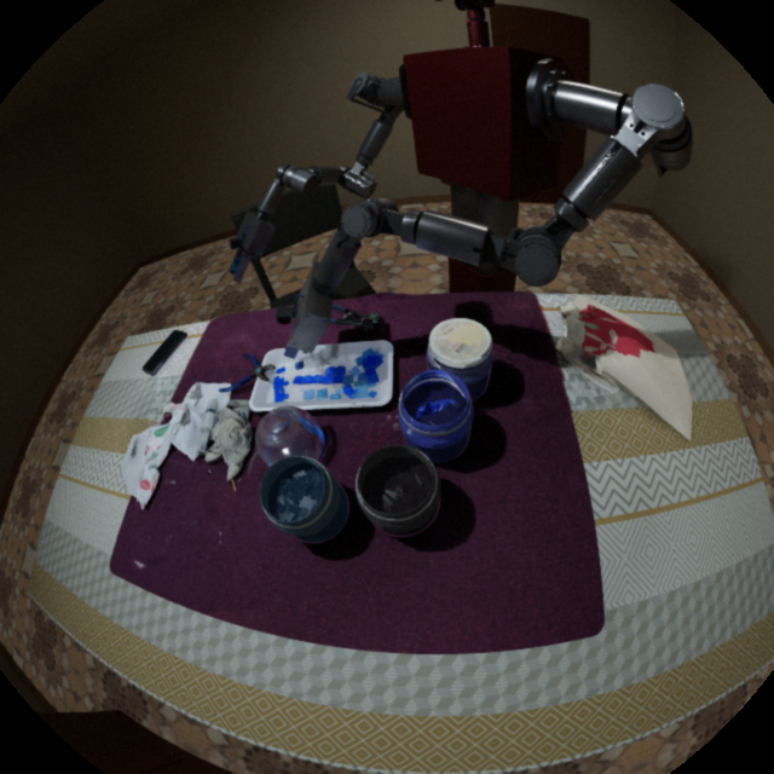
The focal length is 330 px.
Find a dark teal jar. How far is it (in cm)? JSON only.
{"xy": [288, 483], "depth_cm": 43.7}
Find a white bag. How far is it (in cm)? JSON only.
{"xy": [610, 339], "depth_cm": 51.9}
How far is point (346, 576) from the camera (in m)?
0.415
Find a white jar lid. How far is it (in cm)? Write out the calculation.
Location: (460, 341)
Opposite edges: (429, 342), (492, 342)
Span in pixels = 492 - 429 = 63 px
True span: about 9.6 cm
Distance = focal length * true span / span in pixels = 330 * 9.6 / 63 = 50.3 cm
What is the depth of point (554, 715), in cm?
24.0
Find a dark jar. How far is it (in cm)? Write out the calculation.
Location: (394, 472)
Opposite edges: (355, 490), (439, 490)
Span in pixels = 439 - 355 = 84 px
True span: about 10.5 cm
Distance = focal length * true span / span in pixels = 330 * 10.5 / 84 = 41.2 cm
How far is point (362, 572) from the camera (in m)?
0.416
